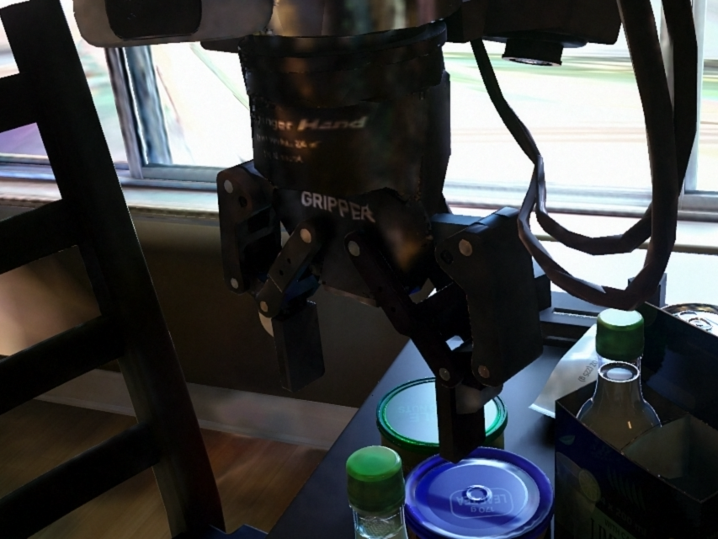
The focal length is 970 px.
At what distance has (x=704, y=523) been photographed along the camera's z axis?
1.540ft

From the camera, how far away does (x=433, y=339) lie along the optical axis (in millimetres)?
354

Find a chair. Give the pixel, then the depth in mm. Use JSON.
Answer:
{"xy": [34, 371], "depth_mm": 956}

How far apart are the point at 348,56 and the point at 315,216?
8.1 centimetres

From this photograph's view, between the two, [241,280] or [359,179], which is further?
[241,280]

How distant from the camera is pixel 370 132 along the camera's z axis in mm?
326

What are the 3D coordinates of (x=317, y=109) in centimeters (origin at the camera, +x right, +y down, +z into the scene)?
(-1.4, -5.4, 32.7)

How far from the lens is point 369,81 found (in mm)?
319

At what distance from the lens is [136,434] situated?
40.85 inches

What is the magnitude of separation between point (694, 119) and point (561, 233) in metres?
0.085

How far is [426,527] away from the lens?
0.535m

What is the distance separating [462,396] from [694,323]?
0.241 m

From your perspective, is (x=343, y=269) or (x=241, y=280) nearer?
(x=343, y=269)

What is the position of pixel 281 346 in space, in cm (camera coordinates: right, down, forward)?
(-3.4, 3.4, 42.8)

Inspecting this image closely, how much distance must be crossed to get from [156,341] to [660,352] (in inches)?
24.55

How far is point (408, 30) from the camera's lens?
32.6cm

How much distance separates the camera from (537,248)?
0.862 ft

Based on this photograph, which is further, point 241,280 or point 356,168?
point 241,280
